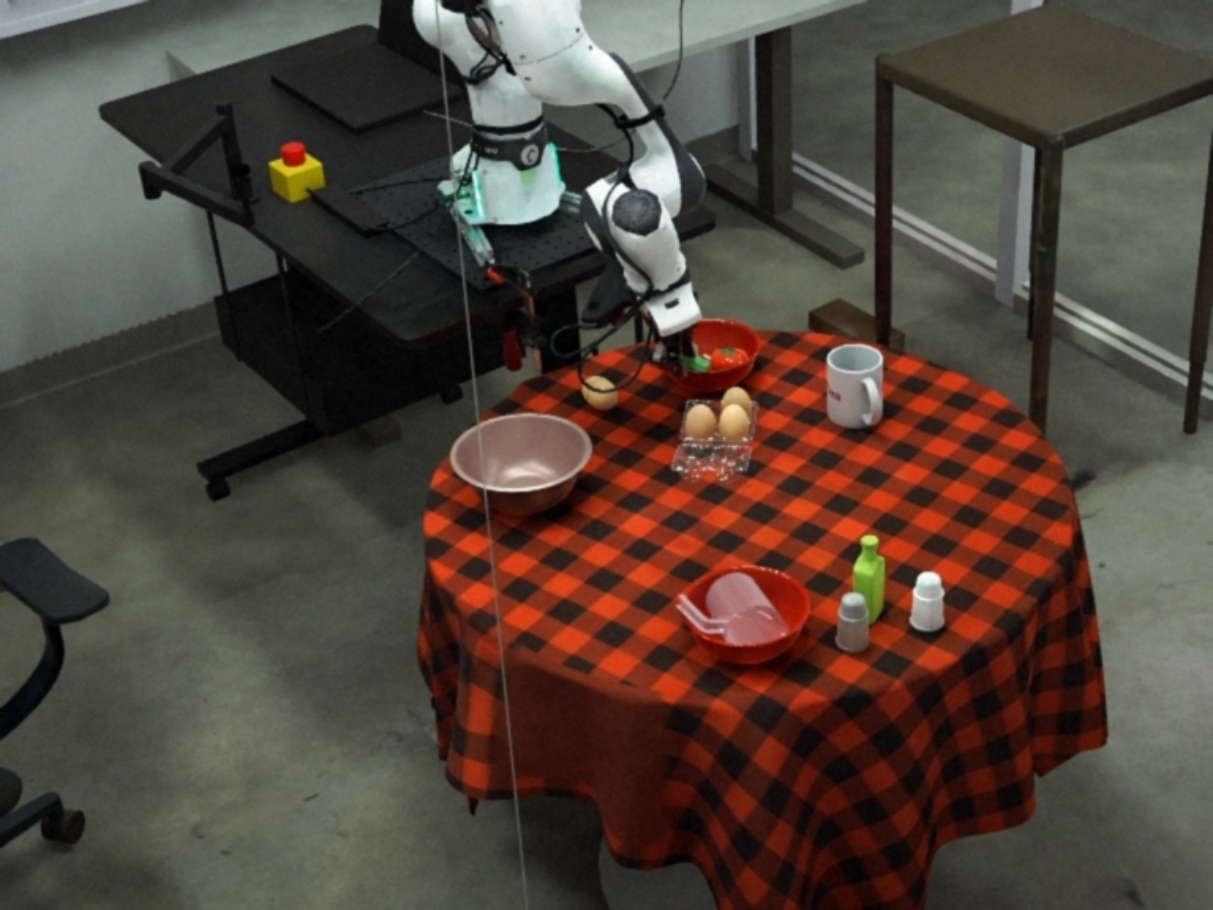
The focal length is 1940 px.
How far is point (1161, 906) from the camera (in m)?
3.03
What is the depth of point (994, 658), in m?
2.46
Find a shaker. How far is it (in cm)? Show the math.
Position in the image: (848, 634)
Edges: (852, 592), (852, 652)
Apparent size = 652 − 592 = 60 px
Actual size ≈ 7.9 cm
Depth = focal length × actual size ÷ apparent size = 1940 × 7.9 ÷ 60 = 255.4 cm
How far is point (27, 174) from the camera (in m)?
4.28
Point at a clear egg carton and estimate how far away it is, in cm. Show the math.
Position in the image: (700, 458)
Edges: (681, 435), (749, 445)
Apparent size = √((749 − 681)² + (445 − 435)²) = 69 px
Actual size ≈ 10.2 cm
Depth = focal length × actual size ÷ apparent size = 1940 × 10.2 ÷ 69 = 286.8 cm
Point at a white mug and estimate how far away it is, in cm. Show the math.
Position in the image: (859, 403)
Edges: (855, 344), (855, 428)
Apparent size = 428 − 344 = 84 px
Actual size ≈ 12.6 cm
Depth = focal length × actual size ÷ apparent size = 1940 × 12.6 ÷ 84 = 291.0 cm
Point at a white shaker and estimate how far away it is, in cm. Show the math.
Position in the image: (923, 590)
Edges: (927, 571), (927, 631)
Apparent size = 631 − 571 = 60 px
Actual size ≈ 8.0 cm
Depth = focal length × actual size ÷ apparent size = 1940 × 8.0 ÷ 60 = 258.7 cm
